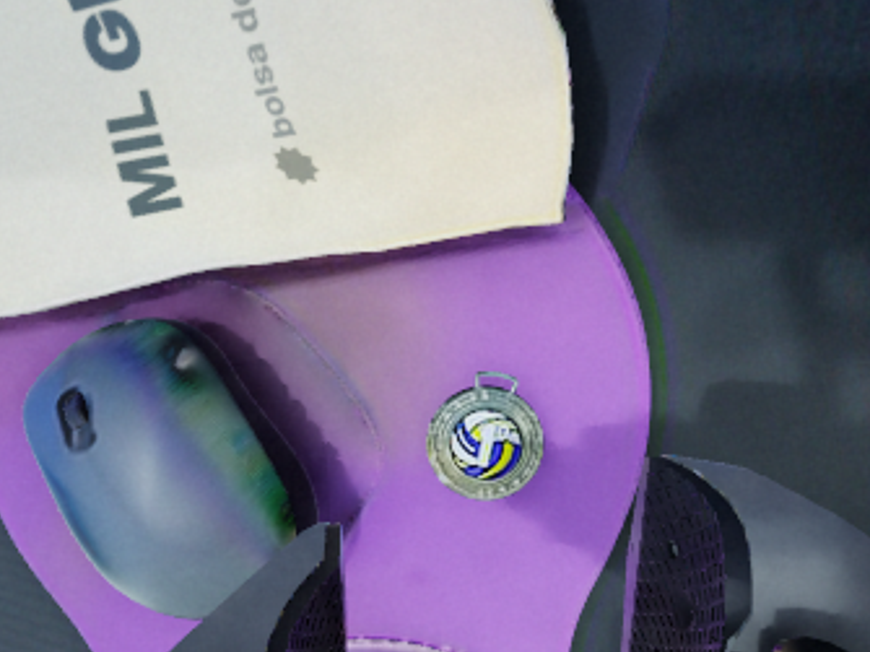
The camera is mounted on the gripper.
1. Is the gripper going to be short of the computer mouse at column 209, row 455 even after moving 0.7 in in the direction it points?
yes
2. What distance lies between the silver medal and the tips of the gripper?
2.1 in from the fingertips.
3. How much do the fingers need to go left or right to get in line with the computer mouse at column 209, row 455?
2.8 in left to line up with the computer mouse at column 209, row 455.
